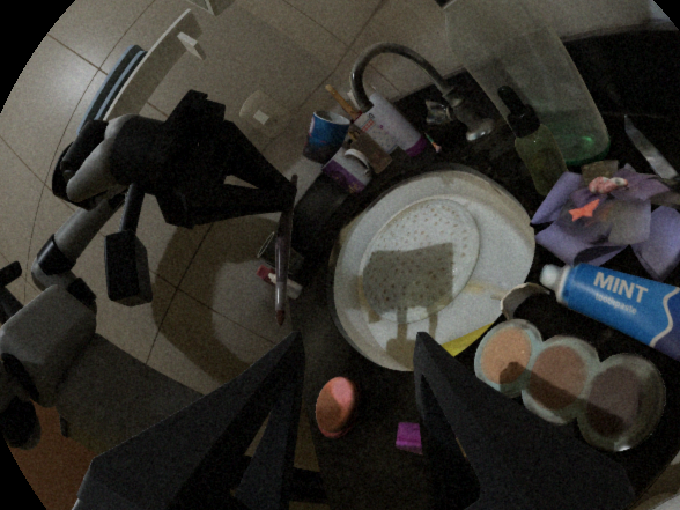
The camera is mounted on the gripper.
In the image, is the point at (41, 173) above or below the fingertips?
above
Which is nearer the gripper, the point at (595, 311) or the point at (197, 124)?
point at (595, 311)
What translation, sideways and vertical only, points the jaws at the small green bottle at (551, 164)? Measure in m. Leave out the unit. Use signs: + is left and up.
[-0.144, 0.060]
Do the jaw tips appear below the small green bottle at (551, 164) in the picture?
yes
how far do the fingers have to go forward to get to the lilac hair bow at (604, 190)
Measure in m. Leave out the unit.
0.056
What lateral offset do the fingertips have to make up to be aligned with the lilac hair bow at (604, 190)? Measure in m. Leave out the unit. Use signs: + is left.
-0.148
